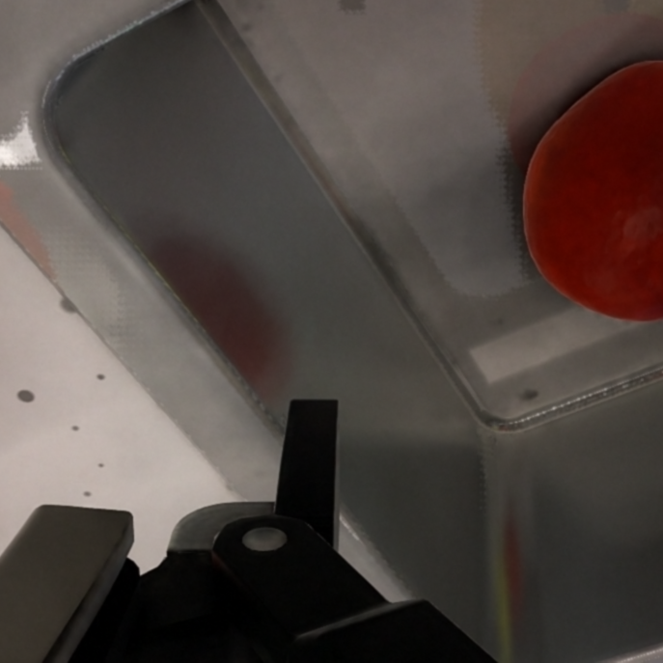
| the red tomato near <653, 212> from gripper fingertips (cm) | 5 |
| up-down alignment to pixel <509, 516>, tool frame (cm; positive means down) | +6 |
